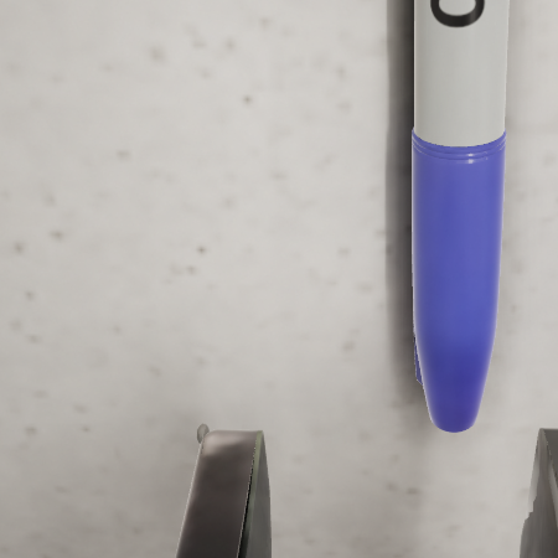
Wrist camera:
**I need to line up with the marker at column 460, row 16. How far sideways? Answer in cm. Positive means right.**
+0.7

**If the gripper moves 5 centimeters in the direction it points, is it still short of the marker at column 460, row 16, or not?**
No.

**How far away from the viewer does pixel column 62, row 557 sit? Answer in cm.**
16.8

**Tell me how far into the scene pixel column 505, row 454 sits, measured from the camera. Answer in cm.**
15.5

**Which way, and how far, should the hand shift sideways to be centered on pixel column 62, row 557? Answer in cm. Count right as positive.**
-6.3

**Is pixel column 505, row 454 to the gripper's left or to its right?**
right

